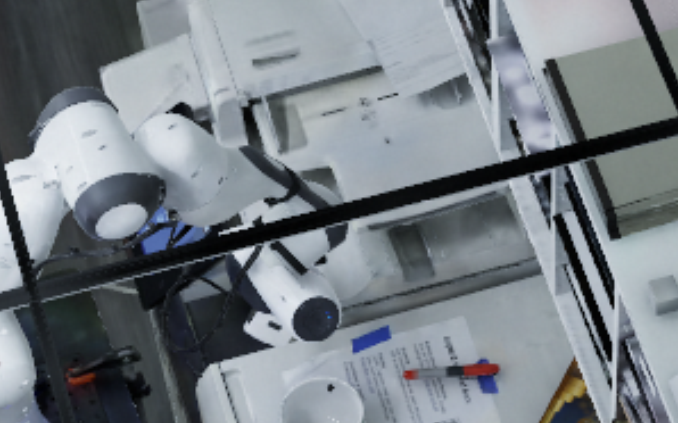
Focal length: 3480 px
Q: The white printed paper at [392, 415] is how far from the camera?
A: The white printed paper at [392, 415] appears at a camera distance of 5.02m.
Q: depth of the surface at [258, 171]
A: The surface at [258, 171] lies at roughly 4.59m from the camera.
Q: In this picture, how far from the camera is the surface at [199, 173]?
A: The z-distance from the camera to the surface at [199, 173] is 4.48m.
Q: Relative to the camera, is the surface at [258, 110] farther off than the surface at [105, 151]?
A: Yes
Q: From the viewpoint of this shot, is the surface at [403, 44] under 2.7m away?
A: No
